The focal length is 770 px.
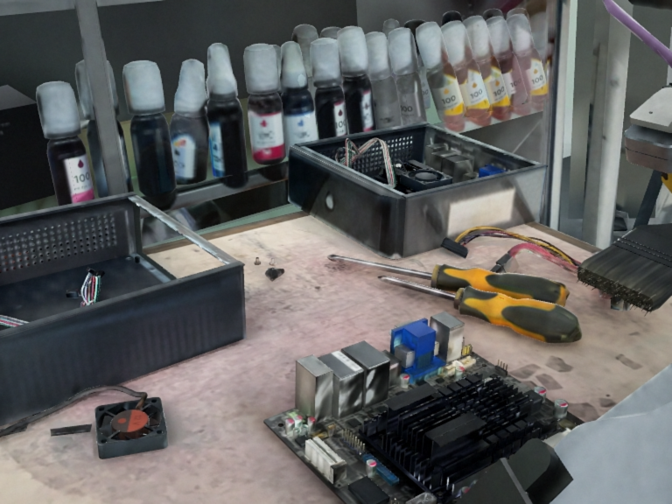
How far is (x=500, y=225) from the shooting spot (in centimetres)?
77.8

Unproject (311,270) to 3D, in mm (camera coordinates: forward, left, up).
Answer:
(687, 22, -17)

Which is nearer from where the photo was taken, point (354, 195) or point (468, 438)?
point (468, 438)

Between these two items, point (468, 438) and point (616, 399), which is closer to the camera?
point (468, 438)

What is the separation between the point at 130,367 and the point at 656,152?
385 mm

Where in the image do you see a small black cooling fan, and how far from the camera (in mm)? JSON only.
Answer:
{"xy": [126, 429], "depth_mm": 460}

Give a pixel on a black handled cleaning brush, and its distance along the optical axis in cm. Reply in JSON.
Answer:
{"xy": [619, 273], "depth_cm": 54.5}

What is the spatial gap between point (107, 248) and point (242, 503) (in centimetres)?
33.6

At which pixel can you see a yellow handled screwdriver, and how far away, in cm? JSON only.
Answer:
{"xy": [485, 307], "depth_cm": 60.3}

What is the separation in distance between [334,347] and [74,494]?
0.215 metres

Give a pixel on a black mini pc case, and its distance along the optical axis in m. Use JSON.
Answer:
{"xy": [503, 199], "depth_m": 0.767}

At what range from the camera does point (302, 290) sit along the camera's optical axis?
2.143 ft

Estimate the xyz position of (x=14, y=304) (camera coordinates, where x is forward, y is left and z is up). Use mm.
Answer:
(610, 256, -41)

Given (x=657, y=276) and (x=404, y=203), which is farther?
(x=404, y=203)

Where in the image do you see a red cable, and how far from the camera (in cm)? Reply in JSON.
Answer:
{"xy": [509, 265], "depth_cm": 68.1}

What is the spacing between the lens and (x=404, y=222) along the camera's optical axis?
0.698 meters

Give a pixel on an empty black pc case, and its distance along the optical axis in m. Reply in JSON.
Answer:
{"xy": [124, 318], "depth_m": 0.504}

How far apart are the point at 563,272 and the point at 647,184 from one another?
4.354 ft

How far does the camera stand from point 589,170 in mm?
1221

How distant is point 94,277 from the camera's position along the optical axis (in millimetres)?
605

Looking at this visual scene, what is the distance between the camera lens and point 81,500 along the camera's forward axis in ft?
1.381

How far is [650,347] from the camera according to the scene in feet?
1.918

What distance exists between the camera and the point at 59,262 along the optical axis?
663mm
